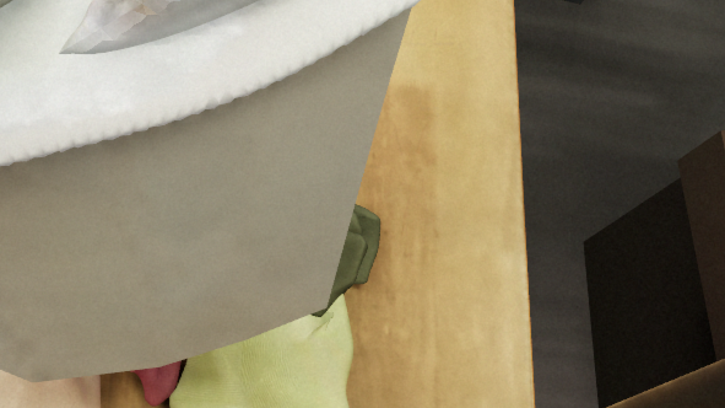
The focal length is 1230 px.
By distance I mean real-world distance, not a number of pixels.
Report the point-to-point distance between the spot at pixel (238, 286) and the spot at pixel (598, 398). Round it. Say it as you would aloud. one hundred forty-two centimetres
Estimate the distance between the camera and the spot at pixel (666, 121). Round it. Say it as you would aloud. two hundred eight centimetres
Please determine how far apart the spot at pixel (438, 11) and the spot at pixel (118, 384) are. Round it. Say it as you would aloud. forty centimetres
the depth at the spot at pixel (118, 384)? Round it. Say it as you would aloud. eighty-six centimetres
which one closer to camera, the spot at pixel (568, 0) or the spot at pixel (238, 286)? the spot at pixel (238, 286)
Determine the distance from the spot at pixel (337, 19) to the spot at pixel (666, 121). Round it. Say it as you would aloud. one hundred eighty-one centimetres
